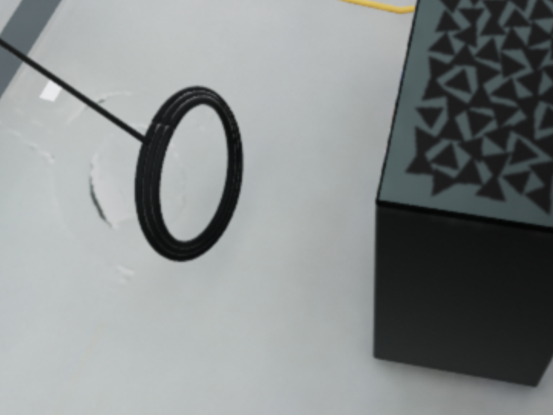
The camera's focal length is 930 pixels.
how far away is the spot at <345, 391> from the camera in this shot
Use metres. roughly 1.33 m
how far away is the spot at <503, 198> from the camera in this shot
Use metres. roughly 0.91 m
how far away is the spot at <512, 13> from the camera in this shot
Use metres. roughly 1.02 m
